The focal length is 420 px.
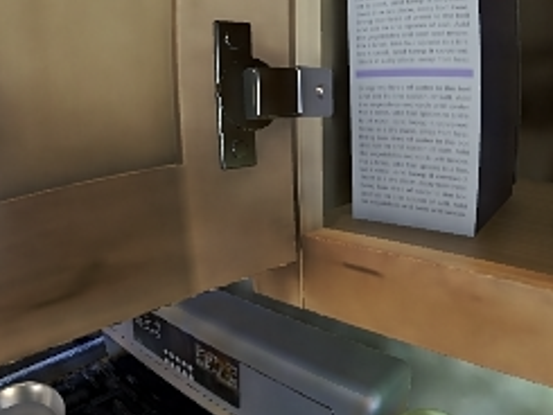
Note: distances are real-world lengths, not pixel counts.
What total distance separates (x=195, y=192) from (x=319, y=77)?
8.3cm

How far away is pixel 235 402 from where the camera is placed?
0.57 metres

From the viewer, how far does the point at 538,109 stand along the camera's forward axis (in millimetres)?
361

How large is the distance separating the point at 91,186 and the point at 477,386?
20.46 inches

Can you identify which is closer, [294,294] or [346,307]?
[346,307]

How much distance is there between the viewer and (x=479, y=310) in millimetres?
150

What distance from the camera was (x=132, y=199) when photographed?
0.15 meters

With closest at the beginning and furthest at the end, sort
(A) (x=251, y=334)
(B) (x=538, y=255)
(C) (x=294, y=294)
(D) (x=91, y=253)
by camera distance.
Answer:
(D) (x=91, y=253), (B) (x=538, y=255), (C) (x=294, y=294), (A) (x=251, y=334)

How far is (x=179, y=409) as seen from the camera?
29.45 inches

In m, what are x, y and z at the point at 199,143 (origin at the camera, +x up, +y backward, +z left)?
(0.025, -0.163, 0.030)

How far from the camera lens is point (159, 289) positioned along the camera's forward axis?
16.1 cm

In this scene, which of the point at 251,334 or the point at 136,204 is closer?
the point at 136,204

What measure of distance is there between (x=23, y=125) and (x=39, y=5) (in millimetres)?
42

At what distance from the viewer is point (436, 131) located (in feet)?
0.65

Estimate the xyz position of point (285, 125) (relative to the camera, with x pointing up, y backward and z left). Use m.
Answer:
(0.037, -0.188, -0.004)

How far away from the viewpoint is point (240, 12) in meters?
0.16

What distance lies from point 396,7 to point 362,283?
5.57 inches
